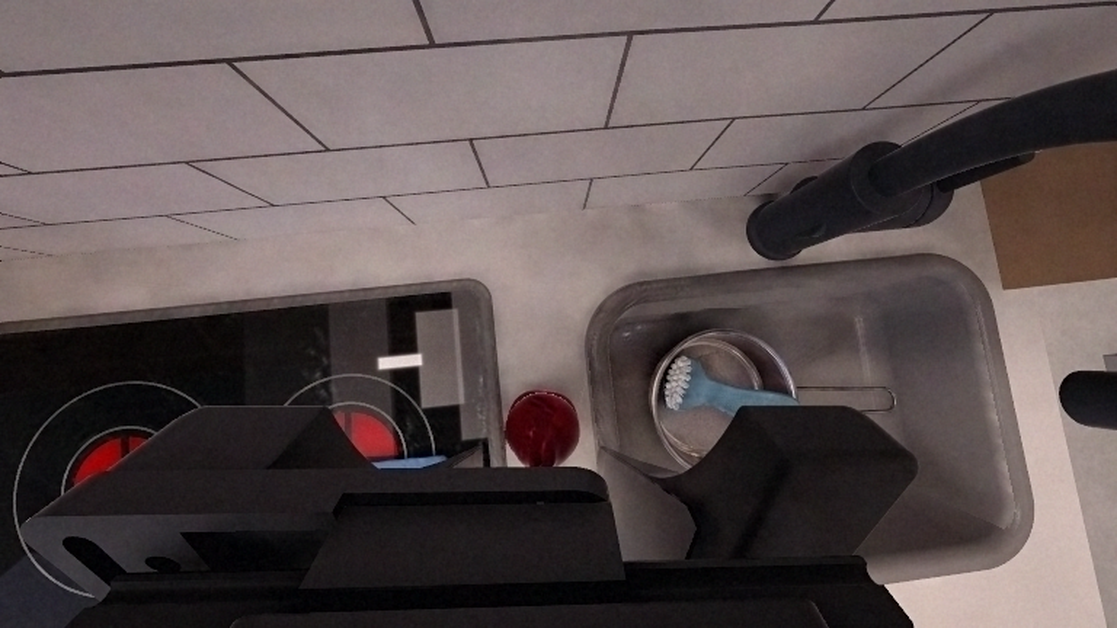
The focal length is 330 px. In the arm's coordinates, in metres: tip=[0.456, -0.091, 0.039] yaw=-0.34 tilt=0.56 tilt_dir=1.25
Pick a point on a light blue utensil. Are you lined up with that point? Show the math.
Light blue utensil: at (679, 381)
Spot straight below the gripper: (541, 434)
Offset right in the picture ~ 0.094 m
Offset up in the picture ~ 0.025 m
Picture right, in the arm's axes = (cos(yaw), sin(yaw)) = (cos(-0.34), sin(-0.34)) = (0.943, -0.333)
Picture up, in the arm's axes = (-sin(yaw), cos(yaw)) = (0.333, 0.943)
Move = offset right * picture right + offset up * picture up = 0.094 * (0.943, -0.333) + 0.025 * (0.333, 0.943) = (0.097, -0.008) m
Target = tip + move = (0.456, -0.091) + (0.097, -0.008) = (0.553, -0.099) m
Length of the move = sqrt(0.097**2 + (-0.008)**2) = 0.097 m
Lined up (within 0.02 m)? 0.097 >= 0.02, so no
